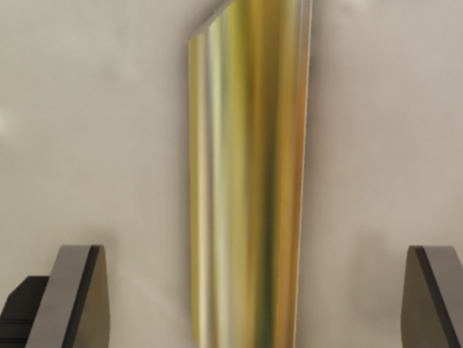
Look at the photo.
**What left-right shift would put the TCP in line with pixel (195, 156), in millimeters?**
12 millimeters to the left, roughly.

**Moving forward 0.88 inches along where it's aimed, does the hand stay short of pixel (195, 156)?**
Yep

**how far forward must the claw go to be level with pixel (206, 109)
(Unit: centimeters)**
I'd say 3.2 centimeters.

